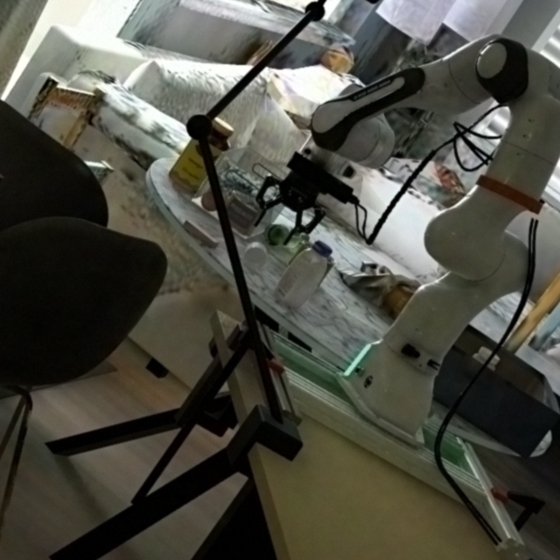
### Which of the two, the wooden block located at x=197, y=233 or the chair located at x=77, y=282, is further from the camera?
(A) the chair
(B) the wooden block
(B)

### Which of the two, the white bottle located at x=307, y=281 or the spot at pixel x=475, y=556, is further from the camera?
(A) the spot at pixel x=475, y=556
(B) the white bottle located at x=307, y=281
(B)

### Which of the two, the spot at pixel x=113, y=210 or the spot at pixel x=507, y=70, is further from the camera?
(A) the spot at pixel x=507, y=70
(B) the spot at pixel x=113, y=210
(B)

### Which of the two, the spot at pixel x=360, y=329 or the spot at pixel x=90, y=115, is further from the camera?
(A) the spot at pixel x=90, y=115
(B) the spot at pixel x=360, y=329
(A)

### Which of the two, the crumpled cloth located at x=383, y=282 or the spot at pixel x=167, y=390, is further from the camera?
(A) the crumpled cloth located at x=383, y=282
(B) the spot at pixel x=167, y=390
(B)

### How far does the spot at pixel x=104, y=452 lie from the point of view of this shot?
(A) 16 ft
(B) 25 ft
(A)

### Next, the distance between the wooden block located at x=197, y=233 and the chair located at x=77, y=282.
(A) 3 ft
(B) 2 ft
(B)

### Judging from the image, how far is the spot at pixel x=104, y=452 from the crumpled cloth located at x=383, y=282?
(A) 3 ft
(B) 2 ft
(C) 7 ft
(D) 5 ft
(A)

